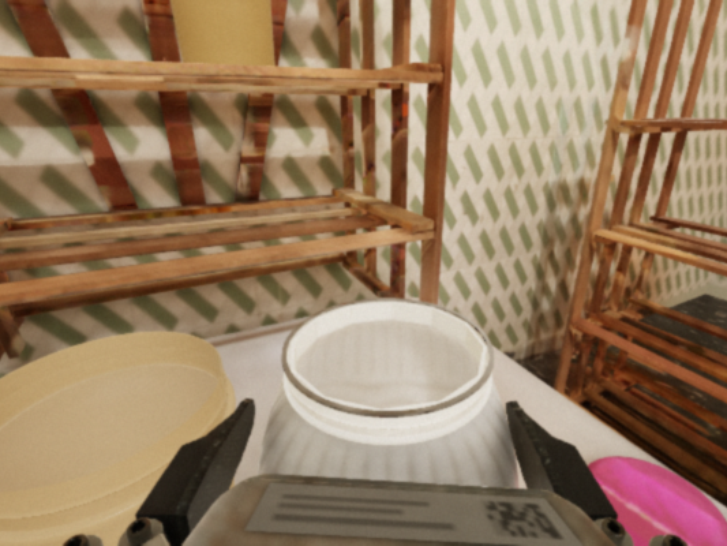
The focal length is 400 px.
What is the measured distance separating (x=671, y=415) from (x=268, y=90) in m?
1.227

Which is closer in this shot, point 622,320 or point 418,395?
point 418,395

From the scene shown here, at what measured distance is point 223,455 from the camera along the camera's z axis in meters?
0.133

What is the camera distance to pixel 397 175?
57.8 cm

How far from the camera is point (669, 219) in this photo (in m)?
0.924

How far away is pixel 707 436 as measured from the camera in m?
0.956

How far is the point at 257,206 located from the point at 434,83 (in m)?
0.359

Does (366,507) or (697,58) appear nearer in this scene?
(366,507)

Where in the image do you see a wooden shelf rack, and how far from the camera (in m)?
[32,18], 0.537 m

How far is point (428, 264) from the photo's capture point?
0.539 metres

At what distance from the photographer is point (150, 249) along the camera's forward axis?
18.71 inches

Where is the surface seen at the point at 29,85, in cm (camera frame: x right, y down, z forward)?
(-36.7, -20.7, 46.6)

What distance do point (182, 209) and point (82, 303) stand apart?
0.669 feet

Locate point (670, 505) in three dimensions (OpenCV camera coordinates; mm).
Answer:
(231, 175, 291)

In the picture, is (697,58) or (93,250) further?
(697,58)

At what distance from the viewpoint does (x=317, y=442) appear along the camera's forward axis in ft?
0.453

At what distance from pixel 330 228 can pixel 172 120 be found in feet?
1.014

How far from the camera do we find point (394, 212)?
1.793ft
